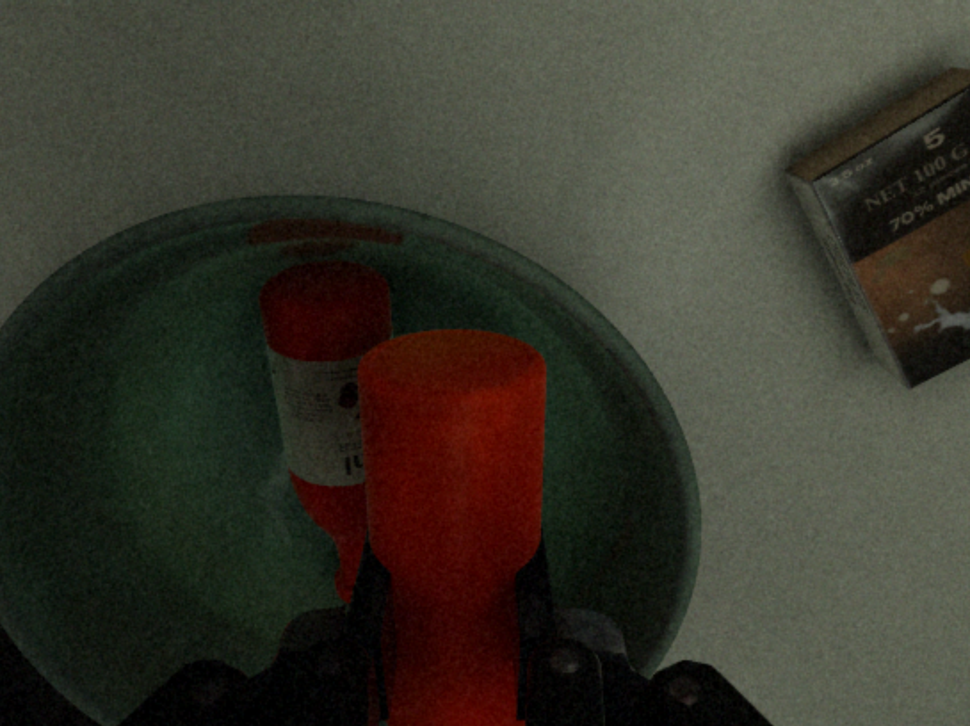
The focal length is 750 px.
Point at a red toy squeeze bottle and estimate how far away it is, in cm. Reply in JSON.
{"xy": [454, 694], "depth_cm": 15.2}
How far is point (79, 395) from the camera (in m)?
0.180
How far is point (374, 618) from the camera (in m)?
0.134
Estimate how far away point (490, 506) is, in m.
0.135
